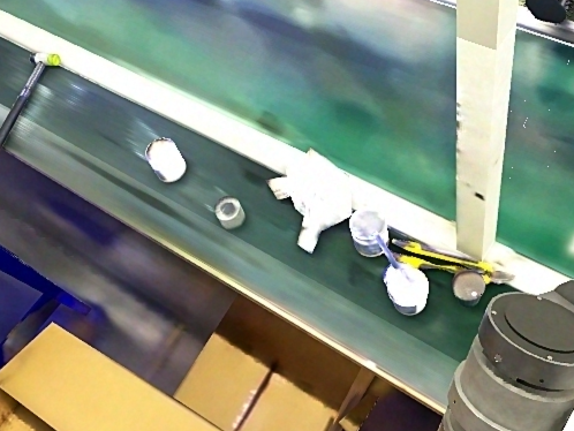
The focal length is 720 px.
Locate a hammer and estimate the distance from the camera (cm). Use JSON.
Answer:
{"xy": [16, 110], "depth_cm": 141.3}

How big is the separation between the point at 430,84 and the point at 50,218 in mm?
1371

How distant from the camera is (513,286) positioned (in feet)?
3.401

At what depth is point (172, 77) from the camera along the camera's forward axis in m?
1.408

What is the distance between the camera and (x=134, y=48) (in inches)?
57.93

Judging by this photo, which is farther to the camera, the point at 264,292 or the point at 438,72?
the point at 438,72

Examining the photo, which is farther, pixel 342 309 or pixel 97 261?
pixel 97 261

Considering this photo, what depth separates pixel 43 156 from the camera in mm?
1361

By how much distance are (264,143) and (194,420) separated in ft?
1.609

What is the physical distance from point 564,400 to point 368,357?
591mm

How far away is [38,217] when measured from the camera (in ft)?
7.260

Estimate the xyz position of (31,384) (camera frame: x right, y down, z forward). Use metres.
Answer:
(-0.469, 0.310, 1.322)

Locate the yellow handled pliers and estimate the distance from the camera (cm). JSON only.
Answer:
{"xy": [455, 257], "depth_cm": 106.5}

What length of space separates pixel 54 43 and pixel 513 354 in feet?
4.304

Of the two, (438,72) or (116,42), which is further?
(116,42)

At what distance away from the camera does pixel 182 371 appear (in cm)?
185.8

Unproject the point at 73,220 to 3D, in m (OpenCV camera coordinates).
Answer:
(-0.648, 0.016, 2.179)

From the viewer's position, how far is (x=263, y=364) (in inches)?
61.80

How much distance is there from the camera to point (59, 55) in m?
1.466

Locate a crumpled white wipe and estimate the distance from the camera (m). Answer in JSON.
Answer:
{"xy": [310, 183], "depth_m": 1.160}
